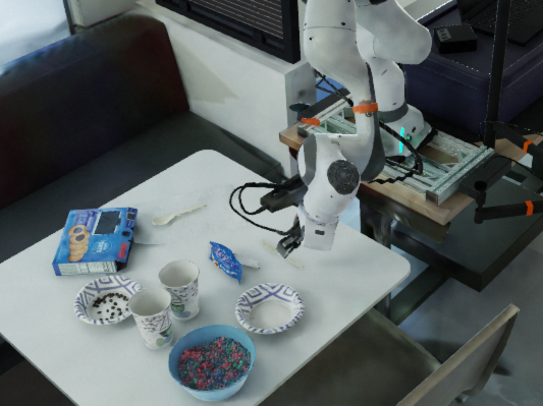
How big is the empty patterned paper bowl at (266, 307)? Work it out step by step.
True size ≈ 15.1 cm
Edges: (235, 308), (304, 308)
Size in pixels = 304 - 235 = 69 px
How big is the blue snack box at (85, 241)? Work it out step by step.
True size ≈ 17.1 cm
Edges: (59, 243), (133, 239)
Size in pixels = √((133 - 59)² + (243 - 239)²) = 74 px
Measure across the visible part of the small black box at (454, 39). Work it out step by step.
True size ≈ 12.3 cm
Edges: (434, 41), (476, 37)
Size in pixels = √((476 - 434)² + (41 - 37)²) = 42 px
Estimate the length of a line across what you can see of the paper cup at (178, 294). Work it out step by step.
True size ≈ 13.3 cm
Edges: (178, 259), (178, 319)
Size in pixels = 319 - 259 = 60 px
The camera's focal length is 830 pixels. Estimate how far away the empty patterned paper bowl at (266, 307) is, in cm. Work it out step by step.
Depth = focal length · true size / size in pixels = 830 · 15.1 / 69 = 181.6 cm
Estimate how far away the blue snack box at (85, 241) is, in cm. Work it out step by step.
Depth = focal length · true size / size in pixels = 830 · 17.1 / 74 = 191.8 cm
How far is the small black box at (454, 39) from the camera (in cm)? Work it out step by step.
Depth = focal length · true size / size in pixels = 830 · 12.3 / 42 = 243.1 cm
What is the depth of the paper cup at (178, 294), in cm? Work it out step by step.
Depth = focal length · true size / size in pixels = 830 · 13.3 / 60 = 184.0 cm
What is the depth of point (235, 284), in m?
1.918
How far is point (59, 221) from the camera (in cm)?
248.5
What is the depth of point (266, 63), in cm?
256.4
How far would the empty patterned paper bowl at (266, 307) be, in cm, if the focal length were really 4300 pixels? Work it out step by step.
Depth = focal length · true size / size in pixels = 4300 · 15.1 / 69 = 941.0 cm
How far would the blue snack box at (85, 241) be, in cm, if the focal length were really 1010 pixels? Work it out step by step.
Depth = focal length · true size / size in pixels = 1010 · 17.1 / 74 = 233.4 cm
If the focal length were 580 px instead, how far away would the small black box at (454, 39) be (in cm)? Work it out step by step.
Depth = focal length · true size / size in pixels = 580 · 12.3 / 42 = 169.9 cm
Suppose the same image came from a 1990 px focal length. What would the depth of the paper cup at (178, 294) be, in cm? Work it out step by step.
Depth = focal length · true size / size in pixels = 1990 · 13.3 / 60 = 441.1 cm
